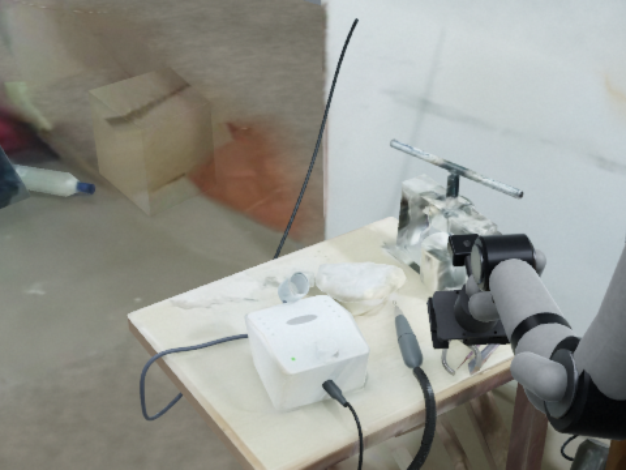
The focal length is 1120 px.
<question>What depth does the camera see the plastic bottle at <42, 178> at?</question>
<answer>3.06 meters</answer>
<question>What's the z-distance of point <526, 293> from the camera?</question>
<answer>1.18 meters</answer>
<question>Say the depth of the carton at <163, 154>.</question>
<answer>2.94 meters</answer>
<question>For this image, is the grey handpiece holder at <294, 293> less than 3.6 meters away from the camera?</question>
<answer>yes</answer>
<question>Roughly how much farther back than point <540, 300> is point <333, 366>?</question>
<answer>0.26 meters</answer>
